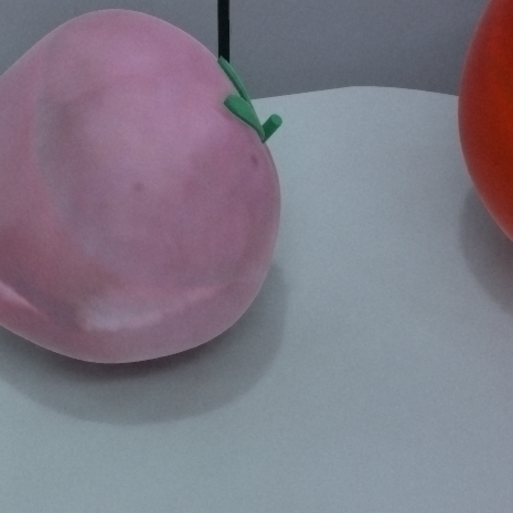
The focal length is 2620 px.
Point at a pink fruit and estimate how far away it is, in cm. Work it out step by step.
Location: (178, 180)
Endpoints: (93, 361), (147, 14)
Apparent size = sqrt((147 - 93)**2 + (361 - 14)**2) = 351 px
Physical size ~ 6.5 cm
Depth = focal length * physical size / apparent size = 2620 * 6.5 / 351 = 48.5 cm
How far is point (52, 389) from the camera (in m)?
0.499
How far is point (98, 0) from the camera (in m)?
0.551
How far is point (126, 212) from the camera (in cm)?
46.1
